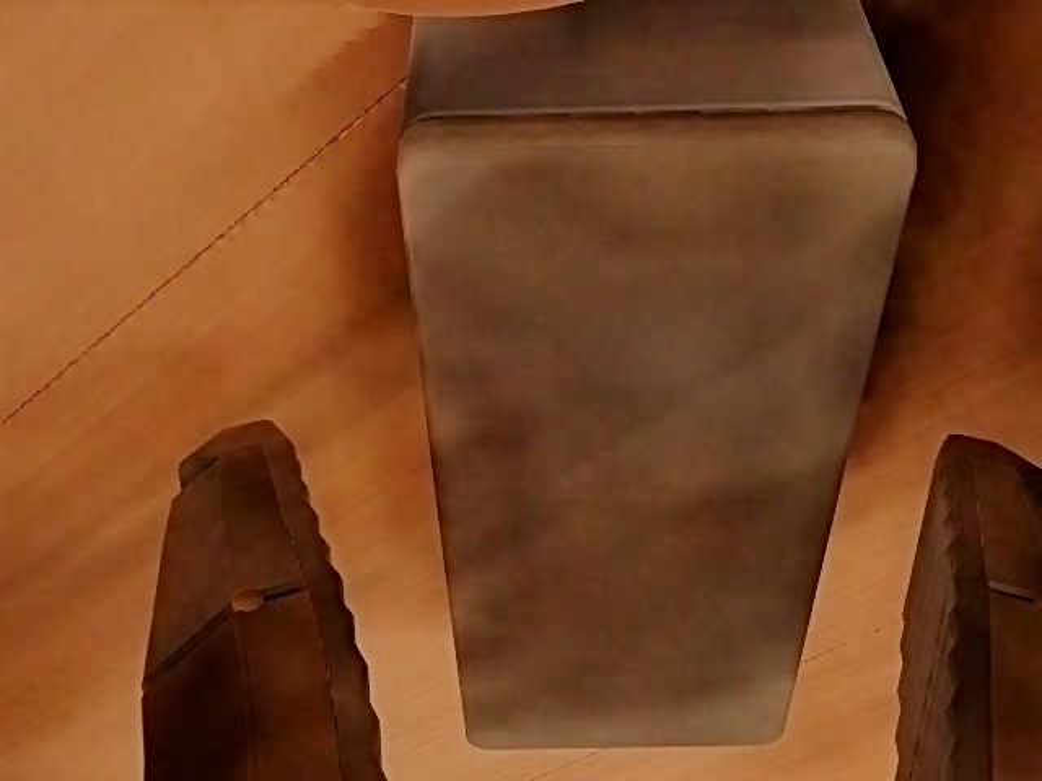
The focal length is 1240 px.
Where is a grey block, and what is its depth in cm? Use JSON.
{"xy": [656, 148], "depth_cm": 12.3}
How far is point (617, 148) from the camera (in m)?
0.12
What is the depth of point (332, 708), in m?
0.12
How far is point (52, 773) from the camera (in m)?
0.28
